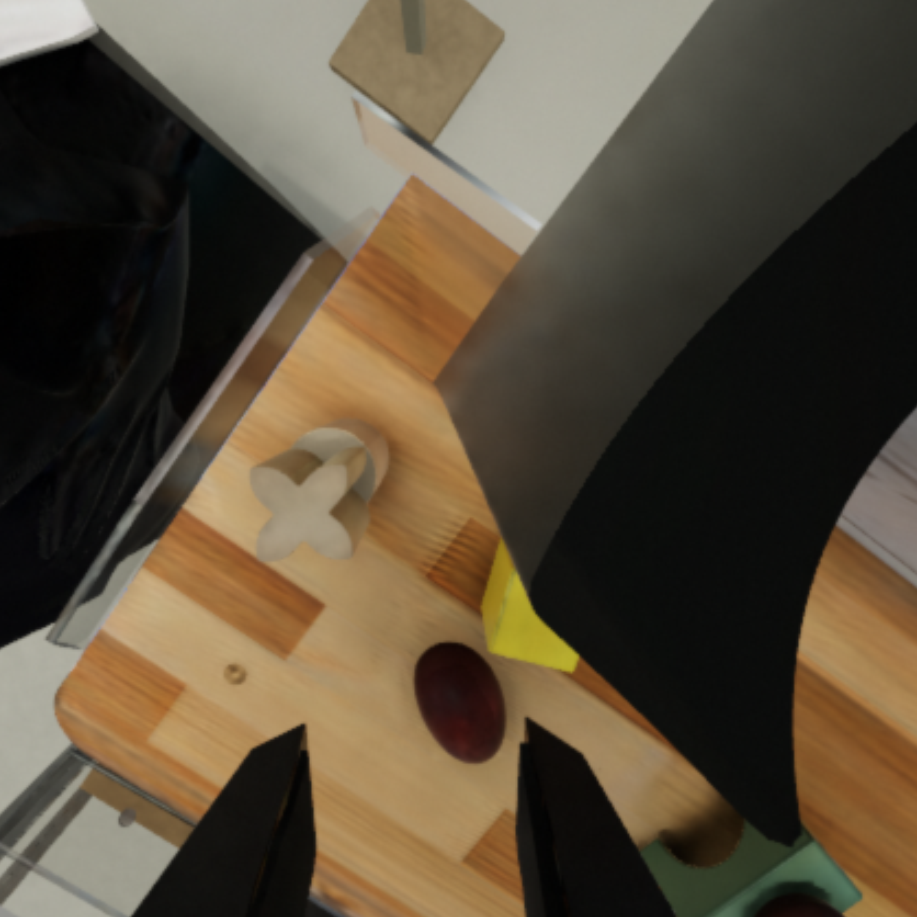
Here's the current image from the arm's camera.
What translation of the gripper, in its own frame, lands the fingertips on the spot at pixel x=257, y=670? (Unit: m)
0.068 metres left / 0.047 metres down / 0.079 metres forward
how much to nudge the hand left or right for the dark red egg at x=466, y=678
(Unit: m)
0.012 metres right
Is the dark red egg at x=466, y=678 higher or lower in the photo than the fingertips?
higher
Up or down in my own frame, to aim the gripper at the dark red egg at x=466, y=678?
down
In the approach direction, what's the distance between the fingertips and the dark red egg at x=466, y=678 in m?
0.069 metres
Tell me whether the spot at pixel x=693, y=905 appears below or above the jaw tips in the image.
below
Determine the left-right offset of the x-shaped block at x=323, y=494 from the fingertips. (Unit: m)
0.025 metres left
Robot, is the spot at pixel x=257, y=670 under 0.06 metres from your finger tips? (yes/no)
no
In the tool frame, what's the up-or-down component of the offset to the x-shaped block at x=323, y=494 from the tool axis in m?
0.045 metres up
